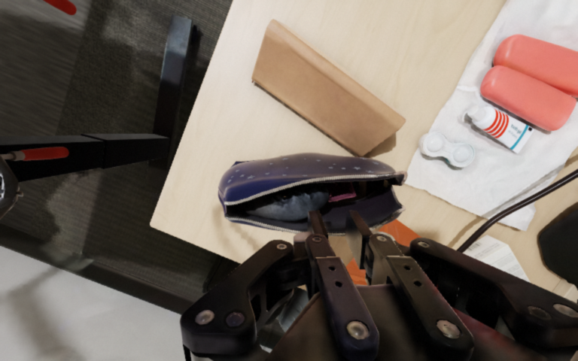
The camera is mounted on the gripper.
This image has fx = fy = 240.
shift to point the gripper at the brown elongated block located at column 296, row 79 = left 2.0 centimetres, up 10.9 centimetres
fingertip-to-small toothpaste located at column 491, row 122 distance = 24.9 centimetres
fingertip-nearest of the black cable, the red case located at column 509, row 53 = the black cable
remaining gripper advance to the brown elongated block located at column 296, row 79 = 11.4 centimetres
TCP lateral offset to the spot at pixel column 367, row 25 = right 6.4 centimetres
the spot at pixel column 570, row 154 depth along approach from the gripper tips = 14.2 centimetres
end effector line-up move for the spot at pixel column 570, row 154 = right 32.7 centimetres, up 2.5 centimetres
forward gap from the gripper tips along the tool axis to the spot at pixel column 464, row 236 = 13.8 centimetres
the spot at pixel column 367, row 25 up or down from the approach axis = up
